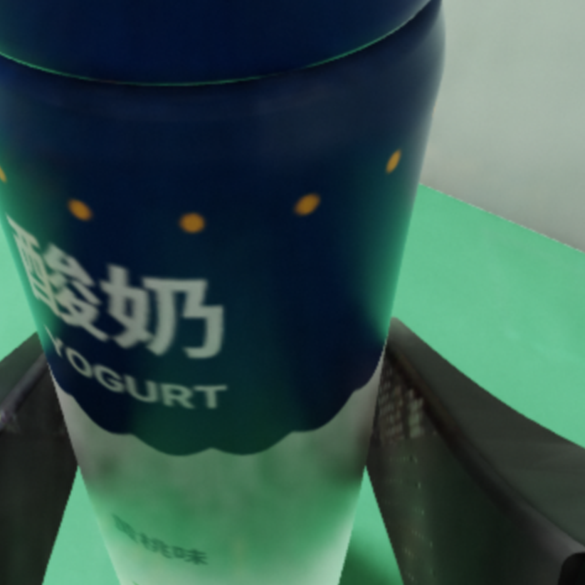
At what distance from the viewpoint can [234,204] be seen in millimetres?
50

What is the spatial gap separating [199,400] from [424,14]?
0.136ft

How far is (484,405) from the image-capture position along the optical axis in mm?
89

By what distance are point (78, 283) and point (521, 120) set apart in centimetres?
19.9

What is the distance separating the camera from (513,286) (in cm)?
23.4

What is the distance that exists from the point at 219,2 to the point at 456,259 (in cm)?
20.9

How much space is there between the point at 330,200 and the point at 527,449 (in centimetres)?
4.1

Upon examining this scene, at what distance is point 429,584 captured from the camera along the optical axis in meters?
0.090

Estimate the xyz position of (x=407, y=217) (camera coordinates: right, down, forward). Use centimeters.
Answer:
(1.1, -0.7, 6.8)

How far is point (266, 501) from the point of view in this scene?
0.289 ft

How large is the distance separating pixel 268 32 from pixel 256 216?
0.014m

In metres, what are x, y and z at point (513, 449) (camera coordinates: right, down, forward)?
(0.023, 0.017, 0.078)

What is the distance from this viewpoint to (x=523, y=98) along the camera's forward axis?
221 millimetres

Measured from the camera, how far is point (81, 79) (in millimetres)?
44

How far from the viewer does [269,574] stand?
106mm

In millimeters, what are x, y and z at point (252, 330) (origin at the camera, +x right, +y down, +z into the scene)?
(-4, 3, 62)

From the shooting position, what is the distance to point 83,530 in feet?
0.570
